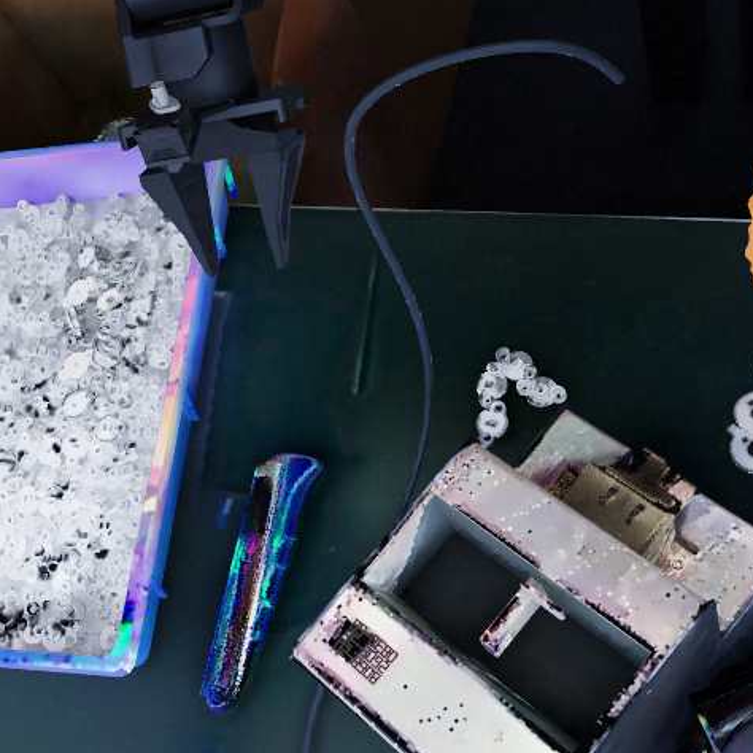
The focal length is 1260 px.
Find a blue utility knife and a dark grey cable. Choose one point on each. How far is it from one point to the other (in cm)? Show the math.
Blue utility knife: at (269, 504), depth ≈ 75.1 cm
Dark grey cable: at (423, 439), depth ≈ 70.0 cm
Offset in the image plane ≈ 9.4 cm
Depth offset = 75.1 - 70.0 = 5.1 cm
Total distance = √(offset in the image plane² + depth offset²) = √(9.4² + 5.1²) = 10.7 cm
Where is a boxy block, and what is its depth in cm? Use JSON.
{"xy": [598, 641], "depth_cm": 57.1}
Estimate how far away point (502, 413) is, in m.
0.74
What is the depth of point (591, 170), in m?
1.39
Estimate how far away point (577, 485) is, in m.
0.60
